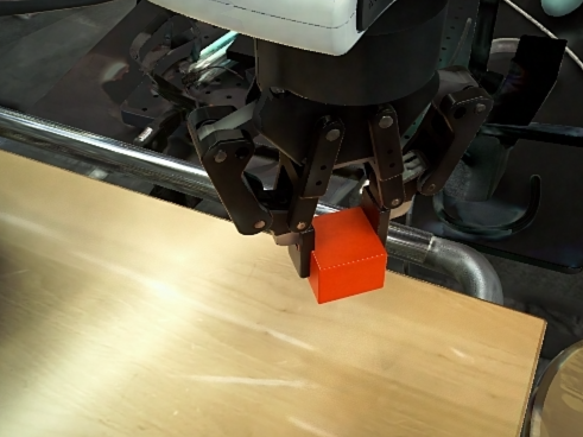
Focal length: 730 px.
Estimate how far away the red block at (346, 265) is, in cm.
37.8
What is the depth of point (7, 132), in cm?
59.1
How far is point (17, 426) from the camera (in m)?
0.38
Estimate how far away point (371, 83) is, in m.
0.26
